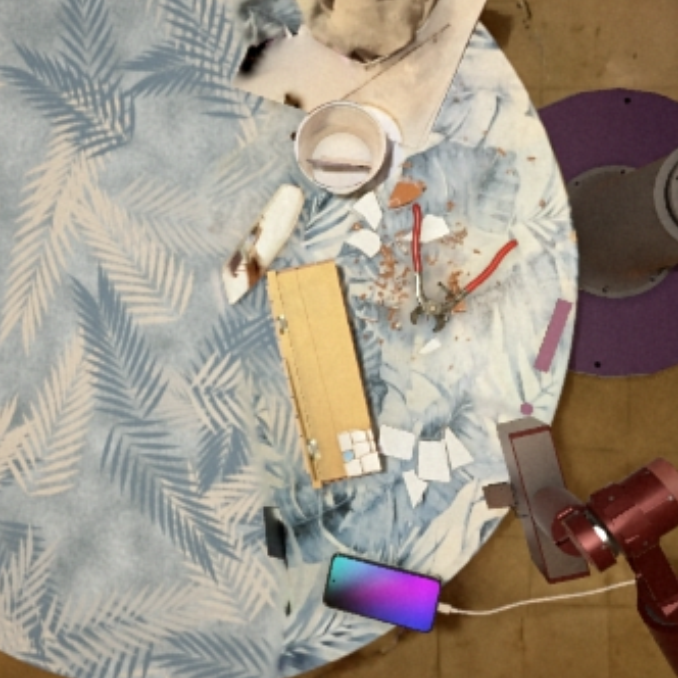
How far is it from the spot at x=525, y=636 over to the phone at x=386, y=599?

88 cm

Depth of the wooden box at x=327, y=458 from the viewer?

95 cm

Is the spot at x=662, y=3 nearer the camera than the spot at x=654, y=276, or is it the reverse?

the spot at x=654, y=276

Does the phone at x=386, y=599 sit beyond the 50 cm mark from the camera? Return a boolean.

true

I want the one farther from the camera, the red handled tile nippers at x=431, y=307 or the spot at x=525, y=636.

the spot at x=525, y=636

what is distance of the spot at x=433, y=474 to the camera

105 cm

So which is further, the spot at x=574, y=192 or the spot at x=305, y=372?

the spot at x=574, y=192

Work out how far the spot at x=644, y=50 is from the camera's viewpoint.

174 cm

